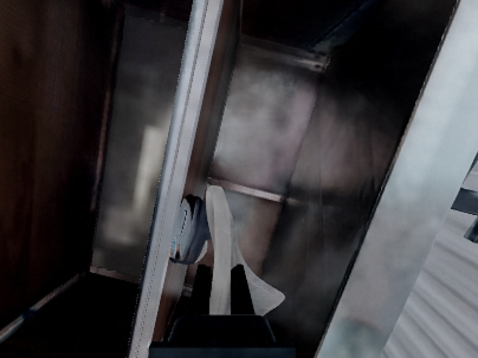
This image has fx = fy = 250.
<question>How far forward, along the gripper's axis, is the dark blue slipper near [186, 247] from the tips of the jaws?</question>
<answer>about 17.8 cm</answer>
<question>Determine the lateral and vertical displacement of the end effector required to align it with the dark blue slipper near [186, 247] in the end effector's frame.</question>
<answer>left 4.7 cm / down 9.6 cm</answer>
